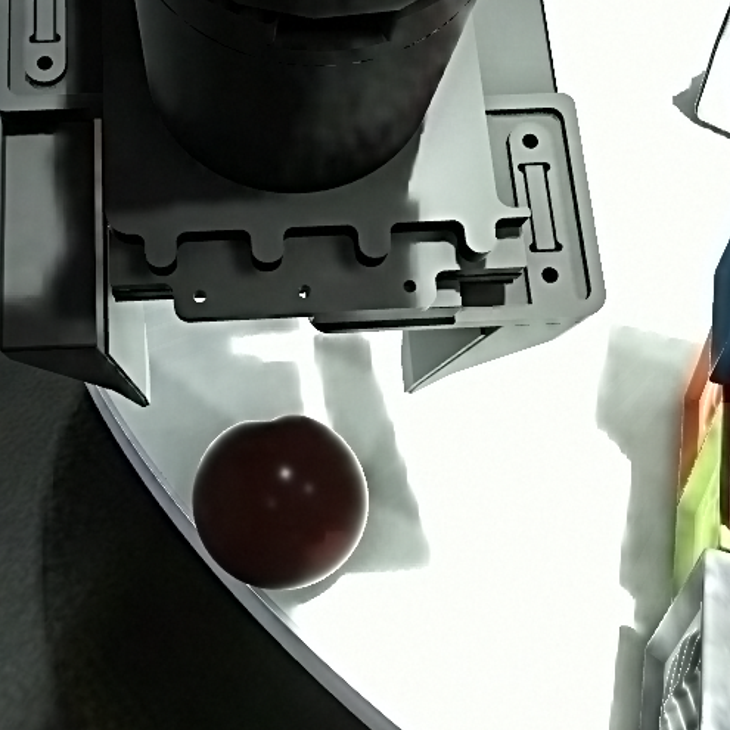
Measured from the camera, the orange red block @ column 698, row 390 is 34 centimeters away.
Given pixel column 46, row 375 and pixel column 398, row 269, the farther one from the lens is pixel column 46, row 375.
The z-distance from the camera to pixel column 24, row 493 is 115 centimeters.
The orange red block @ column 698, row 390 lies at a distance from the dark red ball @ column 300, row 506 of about 17 centimeters.
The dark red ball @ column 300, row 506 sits 25 centimeters from the camera.
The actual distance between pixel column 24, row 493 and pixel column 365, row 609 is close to 99 centimeters.
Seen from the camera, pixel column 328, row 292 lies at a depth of 17 centimeters.
